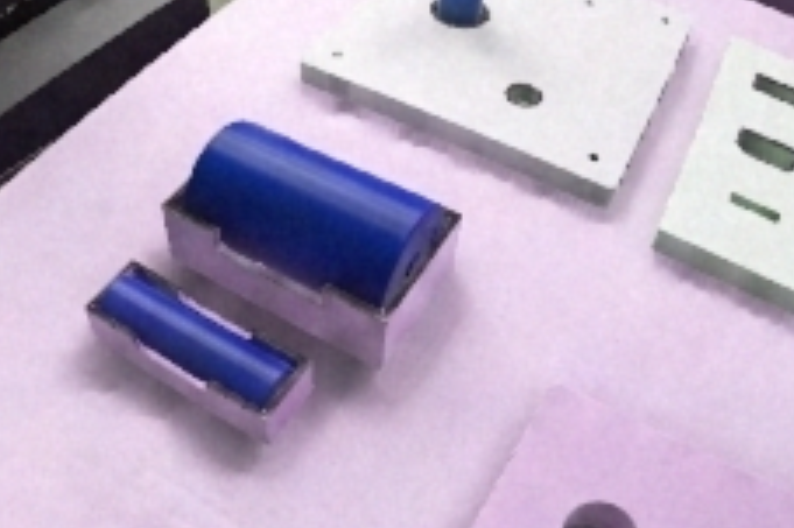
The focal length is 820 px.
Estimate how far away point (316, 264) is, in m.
0.191
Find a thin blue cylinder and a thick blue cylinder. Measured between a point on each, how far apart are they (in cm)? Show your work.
Thin blue cylinder: pixel (166, 340), depth ~ 18.7 cm
Thick blue cylinder: pixel (351, 232), depth ~ 18.7 cm
Gap in the image plane ~ 5.0 cm
Depth gap = 18.7 - 18.7 = 0.0 cm
Distance = sqrt(gap in the image plane**2 + depth gap**2) = sqrt(5.0**2 + 0.0**2) = 5.0 cm
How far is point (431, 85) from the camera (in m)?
0.258
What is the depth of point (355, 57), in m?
0.268
